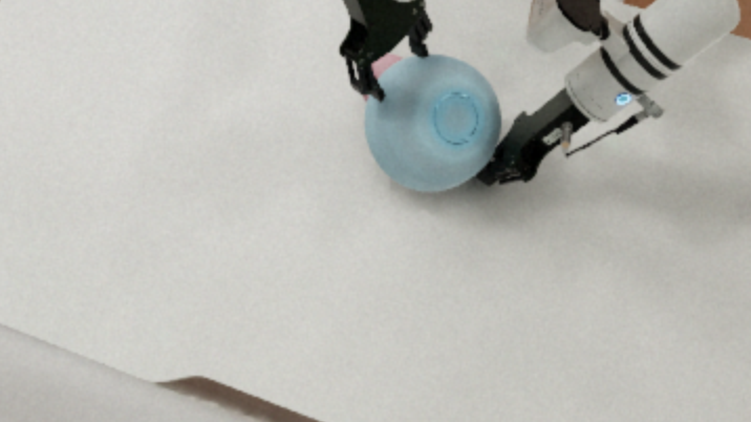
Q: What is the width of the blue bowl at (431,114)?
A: 13.9 cm or so.
